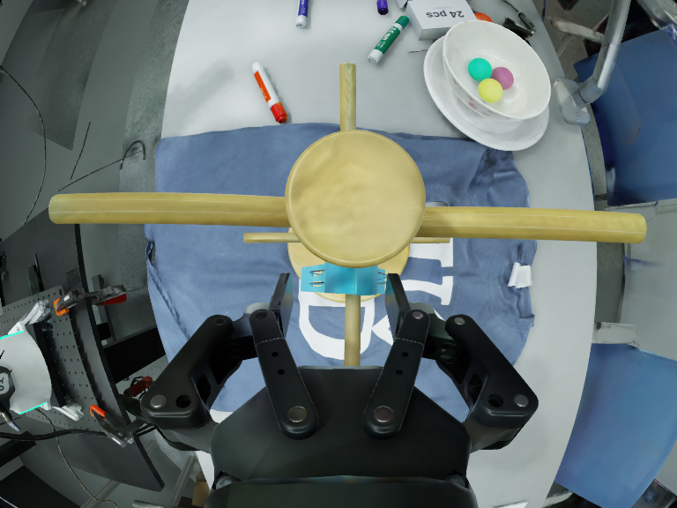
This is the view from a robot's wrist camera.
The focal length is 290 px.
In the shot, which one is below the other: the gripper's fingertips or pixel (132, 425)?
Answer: Pixel (132, 425).
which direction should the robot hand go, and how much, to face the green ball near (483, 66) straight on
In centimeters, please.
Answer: 21.4 cm to the right and 19.7 cm up.
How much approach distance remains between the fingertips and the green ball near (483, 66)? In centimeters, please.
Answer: Approximately 27.0 cm.
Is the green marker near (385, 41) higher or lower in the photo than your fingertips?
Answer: Higher.
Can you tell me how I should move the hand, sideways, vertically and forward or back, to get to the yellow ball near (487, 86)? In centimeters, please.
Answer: 21.7 cm to the right, 16.4 cm up and 26.0 cm forward.
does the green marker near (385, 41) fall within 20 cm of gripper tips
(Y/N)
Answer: N.
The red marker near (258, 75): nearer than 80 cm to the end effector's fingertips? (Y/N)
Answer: Y.
